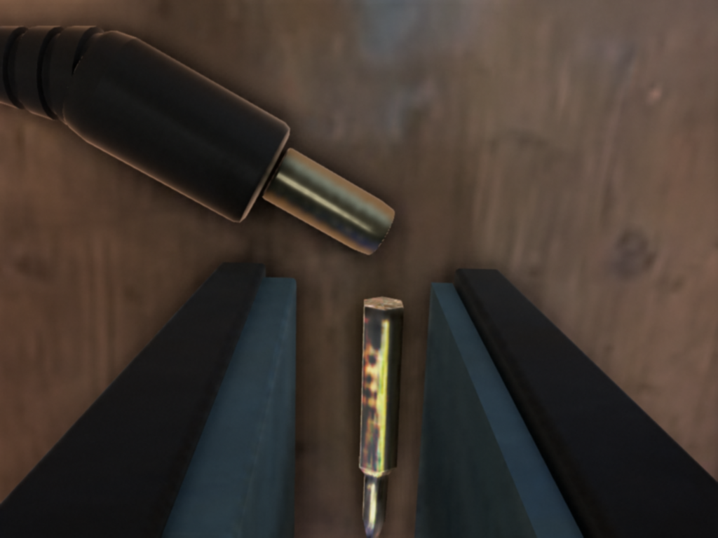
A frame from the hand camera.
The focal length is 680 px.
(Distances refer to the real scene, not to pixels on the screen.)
Straight-line distance, the point at (211, 452) to the point at (693, 192): 2 inches.
The estimated depth of the point at (577, 207) from the camera is 3 inches.
The distance from the camera to the point at (163, 87) is 2 inches.
